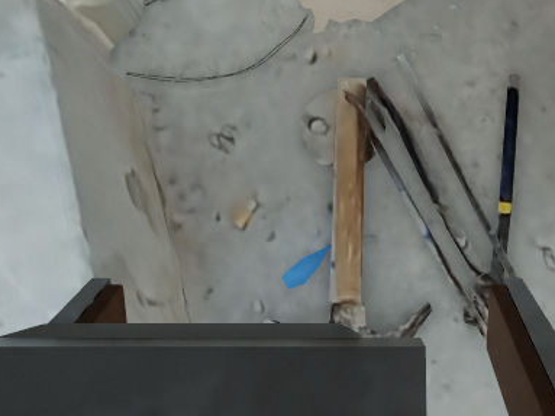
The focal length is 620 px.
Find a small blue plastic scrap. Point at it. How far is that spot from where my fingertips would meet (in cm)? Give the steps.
Where the fingertips would meet: at (307, 315), depth ~ 12.7 cm
Small blue plastic scrap: at (294, 276), depth ~ 53.1 cm
Forward = object depth - fingertip depth = 53.1 - 12.7 = 40.4 cm
Right of the fingertips ~ -4.6 cm
Down from the fingertips ~ 9.0 cm
Total distance = sqrt(forward**2 + right**2 + down**2) = sqrt(40.4**2 + (-4.6)**2 + 9.0**2) = 41.6 cm
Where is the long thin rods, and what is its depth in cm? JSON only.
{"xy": [471, 193], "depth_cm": 53.3}
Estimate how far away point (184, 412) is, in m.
0.02
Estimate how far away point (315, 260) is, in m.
0.54
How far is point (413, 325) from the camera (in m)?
0.50
